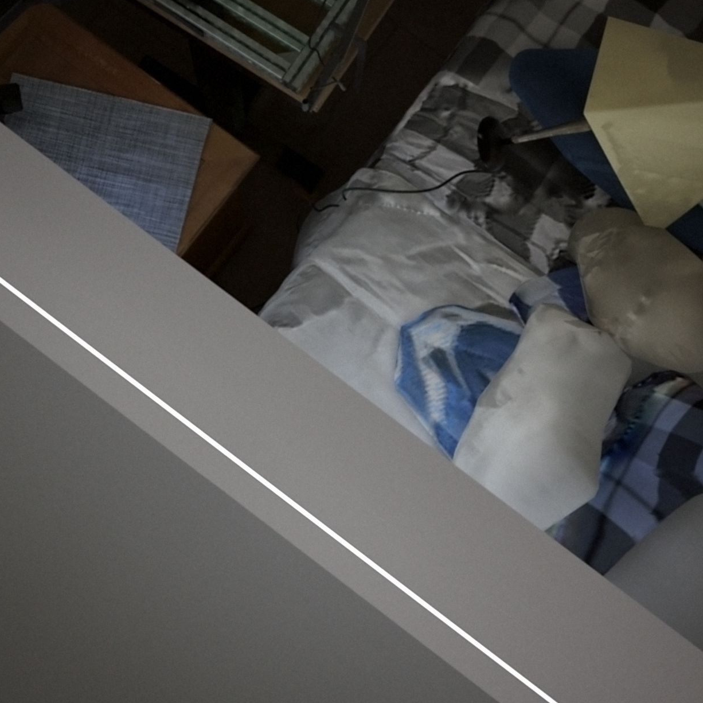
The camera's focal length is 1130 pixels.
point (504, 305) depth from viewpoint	243 centimeters
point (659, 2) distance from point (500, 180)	56 centimeters
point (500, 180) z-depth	246 centimeters
